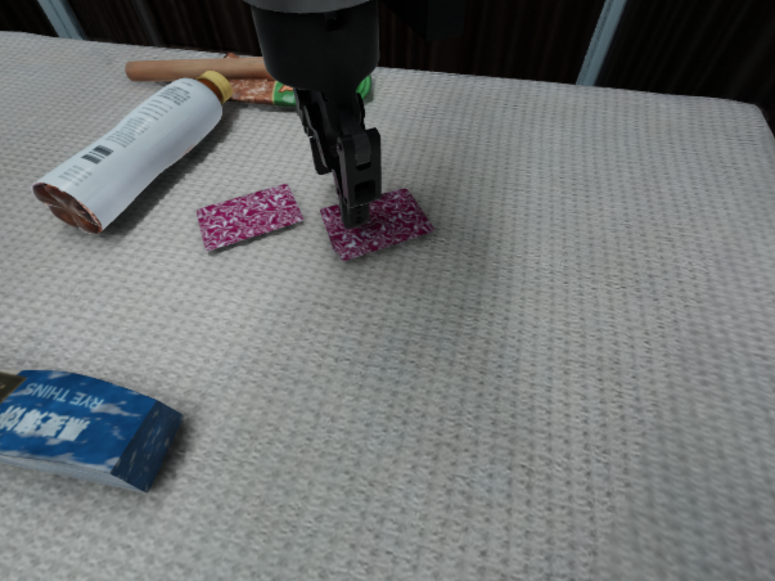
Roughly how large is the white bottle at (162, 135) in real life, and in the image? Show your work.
True size: about 19.4 cm
Opposite edges: (55, 216), (221, 92)
Size in pixels = sqrt((221 - 55)^2 + (216 - 92)^2) = 207 px
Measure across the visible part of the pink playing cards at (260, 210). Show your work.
True size: about 8.6 cm
Opposite edges: (200, 230), (295, 200)
Size in pixels = sqrt((295 - 200)^2 + (230 - 200)^2) = 100 px
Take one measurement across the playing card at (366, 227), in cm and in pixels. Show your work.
True size: about 8.6 cm
Opposite edges: (331, 239), (421, 209)
Size in pixels = sqrt((421 - 331)^2 + (239 - 209)^2) = 95 px
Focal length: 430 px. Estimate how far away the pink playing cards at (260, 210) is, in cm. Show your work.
Distance = focal length * true size / size in pixels = 430 * 8.6 / 100 = 37.0 cm
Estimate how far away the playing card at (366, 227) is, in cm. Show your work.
Distance = focal length * true size / size in pixels = 430 * 8.6 / 95 = 38.9 cm
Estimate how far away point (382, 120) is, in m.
0.497
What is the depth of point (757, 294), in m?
0.339
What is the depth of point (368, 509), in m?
0.243
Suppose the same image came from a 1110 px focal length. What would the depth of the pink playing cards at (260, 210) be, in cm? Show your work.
Distance = focal length * true size / size in pixels = 1110 * 8.6 / 100 = 95.5 cm
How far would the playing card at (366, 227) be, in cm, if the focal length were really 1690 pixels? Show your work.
Distance = focal length * true size / size in pixels = 1690 * 8.6 / 95 = 153.0 cm
